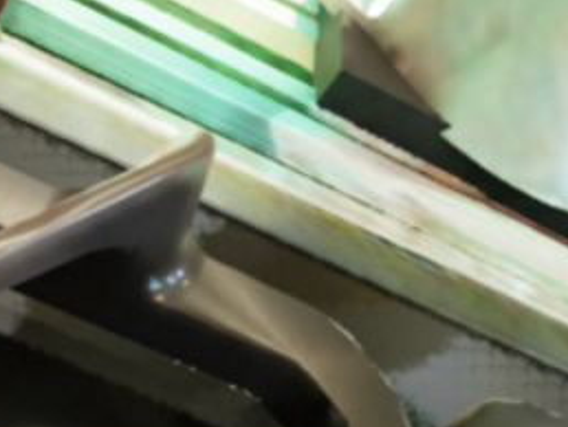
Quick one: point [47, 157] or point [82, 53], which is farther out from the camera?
point [82, 53]

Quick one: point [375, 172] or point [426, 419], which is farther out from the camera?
point [375, 172]

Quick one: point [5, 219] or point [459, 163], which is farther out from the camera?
point [459, 163]

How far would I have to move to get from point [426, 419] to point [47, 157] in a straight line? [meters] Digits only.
0.103

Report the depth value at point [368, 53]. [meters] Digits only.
0.499

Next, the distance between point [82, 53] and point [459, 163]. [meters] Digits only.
0.159

